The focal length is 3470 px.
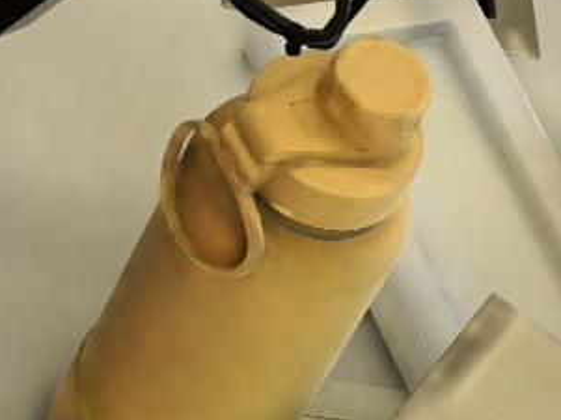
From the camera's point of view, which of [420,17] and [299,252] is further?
[420,17]

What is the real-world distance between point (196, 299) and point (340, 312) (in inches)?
2.14

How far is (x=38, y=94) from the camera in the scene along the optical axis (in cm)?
155.0

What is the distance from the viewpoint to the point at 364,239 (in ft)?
4.23

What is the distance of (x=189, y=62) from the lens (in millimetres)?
1591

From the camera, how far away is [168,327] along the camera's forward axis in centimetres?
132.9

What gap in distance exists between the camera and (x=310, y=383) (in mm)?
1353

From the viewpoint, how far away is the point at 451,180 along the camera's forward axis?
1578mm

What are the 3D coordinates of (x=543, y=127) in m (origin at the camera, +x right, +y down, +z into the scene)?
(0.124, -0.039, 1.639)

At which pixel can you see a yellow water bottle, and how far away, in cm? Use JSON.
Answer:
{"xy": [198, 364], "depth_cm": 133.1}

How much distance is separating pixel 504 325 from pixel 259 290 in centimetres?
15.6

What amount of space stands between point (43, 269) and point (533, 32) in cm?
30.6

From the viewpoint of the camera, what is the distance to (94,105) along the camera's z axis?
5.109ft

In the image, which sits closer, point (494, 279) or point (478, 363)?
point (478, 363)

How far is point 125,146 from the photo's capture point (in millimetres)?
1549

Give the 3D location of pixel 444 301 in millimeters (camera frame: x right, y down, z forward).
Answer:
(73, 40, 1536)

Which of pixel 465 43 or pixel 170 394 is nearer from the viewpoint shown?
pixel 170 394

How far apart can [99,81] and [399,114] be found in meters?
0.34
